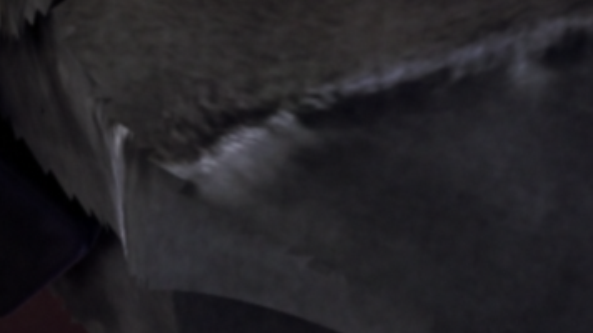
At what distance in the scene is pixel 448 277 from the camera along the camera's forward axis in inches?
18.97

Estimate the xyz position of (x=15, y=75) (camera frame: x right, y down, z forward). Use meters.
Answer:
(-0.031, -0.010, 0.534)

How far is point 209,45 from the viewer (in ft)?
1.62

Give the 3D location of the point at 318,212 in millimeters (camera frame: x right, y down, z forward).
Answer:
(2, 5, 484)

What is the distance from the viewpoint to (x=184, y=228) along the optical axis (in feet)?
1.70

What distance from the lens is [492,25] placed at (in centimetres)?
48.2

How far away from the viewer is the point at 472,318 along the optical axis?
482 mm

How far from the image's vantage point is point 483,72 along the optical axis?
48.1 cm

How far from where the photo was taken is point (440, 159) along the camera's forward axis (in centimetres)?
48.1

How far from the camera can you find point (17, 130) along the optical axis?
1.758 ft

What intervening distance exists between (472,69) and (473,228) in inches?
0.63

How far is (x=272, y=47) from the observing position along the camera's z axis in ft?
1.61

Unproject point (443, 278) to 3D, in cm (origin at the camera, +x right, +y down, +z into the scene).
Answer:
(1.5, 1.1, 48.2)
